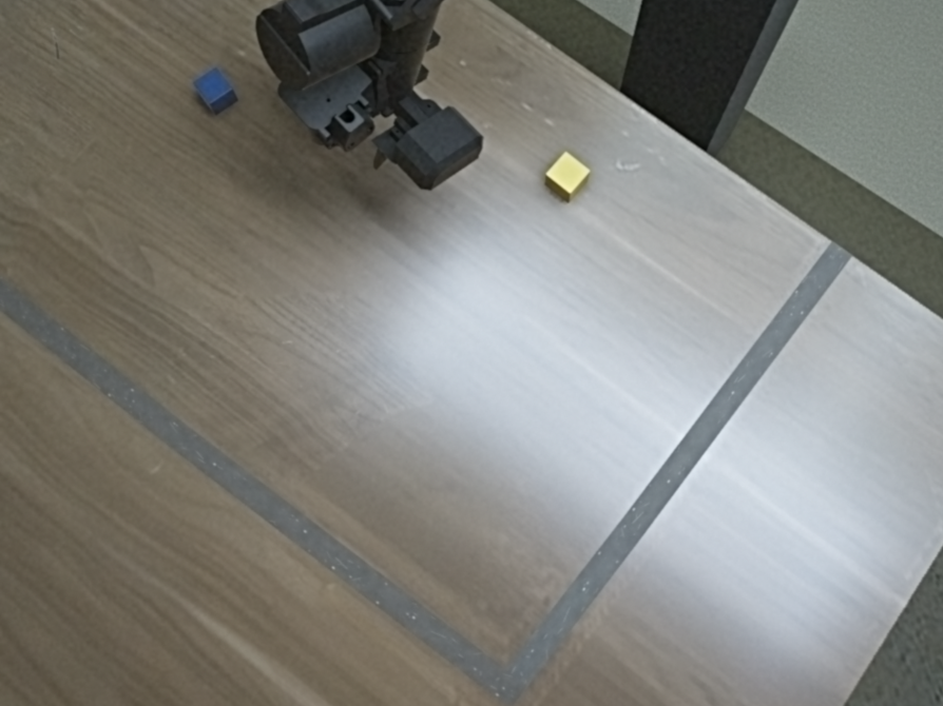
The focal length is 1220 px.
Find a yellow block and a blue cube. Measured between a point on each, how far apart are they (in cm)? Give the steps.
Yellow block: pixel (568, 168), depth ≈ 103.2 cm
Blue cube: pixel (222, 99), depth ≈ 104.6 cm
Difference in the image plane ≈ 30.1 cm
Depth difference = 104.6 - 103.2 = 1.4 cm
Distance = sqrt(difference in the image plane^2 + depth difference^2) = sqrt(30.1^2 + 1.4^2) = 30.1 cm
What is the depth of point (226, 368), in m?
1.002
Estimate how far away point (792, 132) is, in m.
1.877
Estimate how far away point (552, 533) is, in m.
0.976
